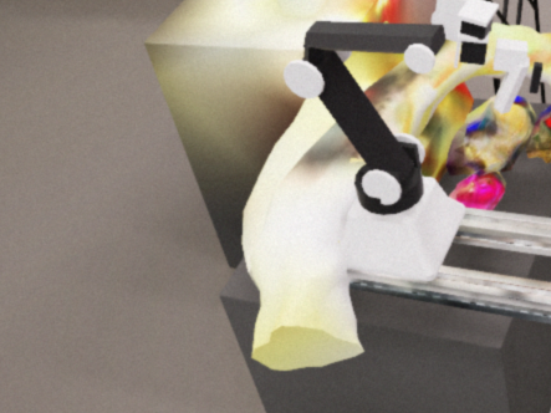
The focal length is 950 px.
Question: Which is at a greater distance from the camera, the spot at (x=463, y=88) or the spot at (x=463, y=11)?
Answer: spot at (x=463, y=88)

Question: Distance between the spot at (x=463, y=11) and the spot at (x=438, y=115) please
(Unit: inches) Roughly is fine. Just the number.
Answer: 19

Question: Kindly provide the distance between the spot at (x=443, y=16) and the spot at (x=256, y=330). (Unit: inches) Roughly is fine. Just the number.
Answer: 15

